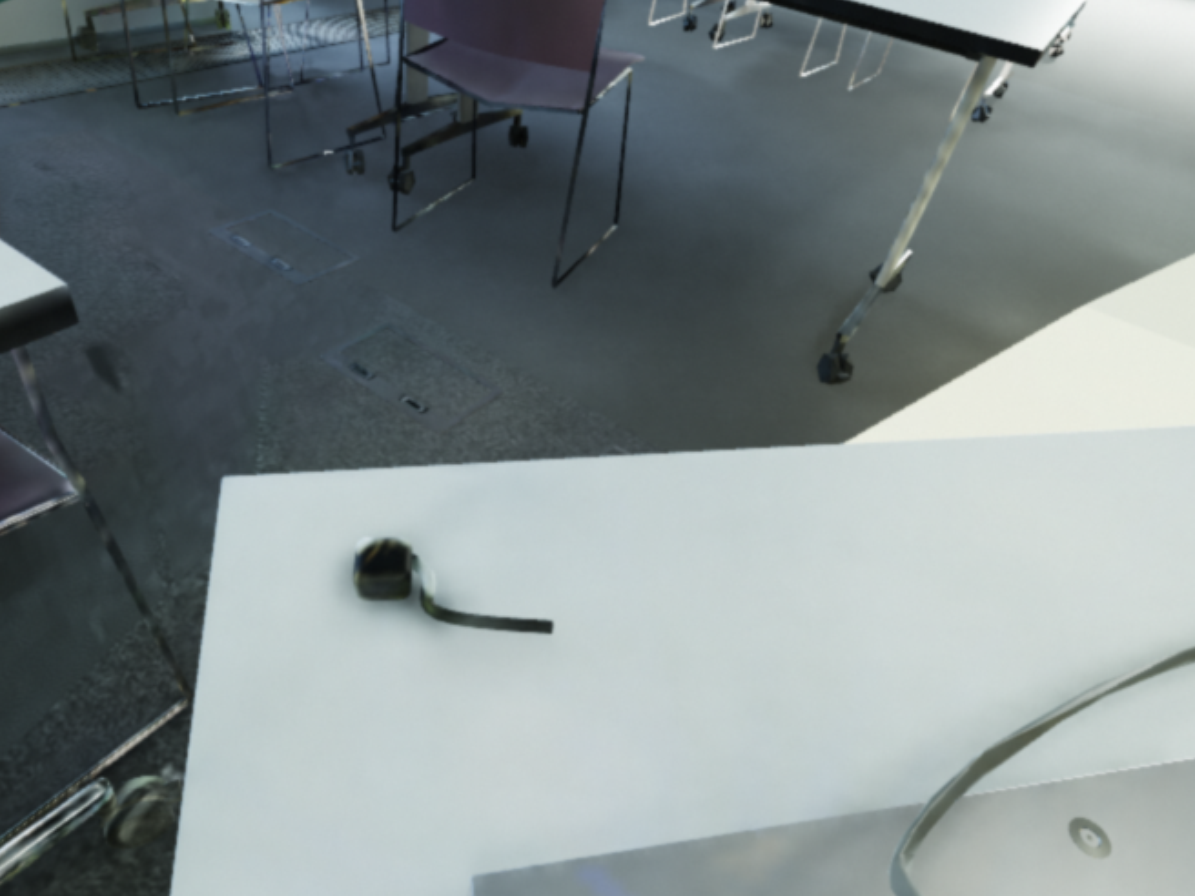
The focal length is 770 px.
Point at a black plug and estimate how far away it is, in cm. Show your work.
Position in the image: (385, 570)
Edge pixels: (383, 537), (383, 600)
Apparent size = 600 − 537 = 63 px
Real size ≈ 2.3 cm
Distance from the camera = focal length × real size ÷ apparent size = 770 × 2.3 ÷ 63 = 28.1 cm
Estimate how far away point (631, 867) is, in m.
0.210
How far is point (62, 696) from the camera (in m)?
1.020
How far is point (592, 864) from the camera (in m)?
0.210
